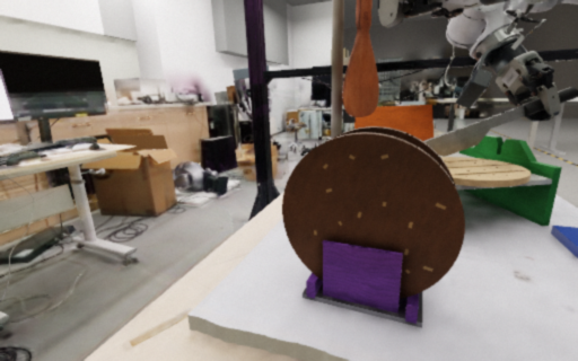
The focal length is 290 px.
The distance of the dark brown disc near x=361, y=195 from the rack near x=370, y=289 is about 9.6 cm.
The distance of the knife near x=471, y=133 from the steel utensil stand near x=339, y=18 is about 30.8 cm.
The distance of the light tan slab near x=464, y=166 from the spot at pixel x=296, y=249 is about 35.7 cm.
